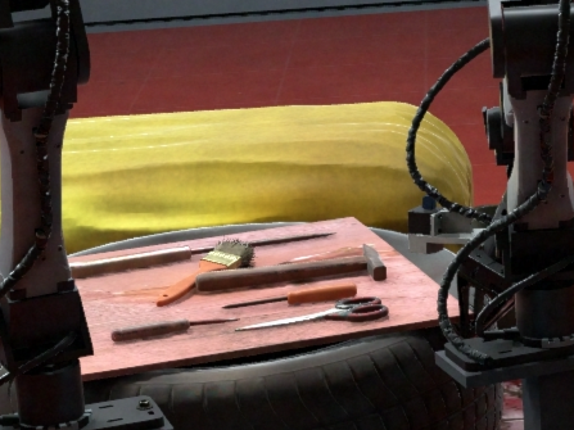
camera to the spot at <251, 402> distance pls
1. 2.18 m
2. 4.01 m
-> 1. 2.18 m
How far is the orange screwdriver near <295, 295> from me, looking through this camera?
1. 2.36 m
2. 1.13 m
-> 1. 2.36 m
closest to cam between the scissors near <361, 306> and the spot at <471, 123>?
1. the spot at <471, 123>
2. the scissors near <361, 306>
-> 2. the scissors near <361, 306>
Q: distance between the orange screwdriver near <295, 295> and the orange handled paint brush near <242, 256>?
1. 0.16 m
2. 0.08 m
-> 1. 0.16 m
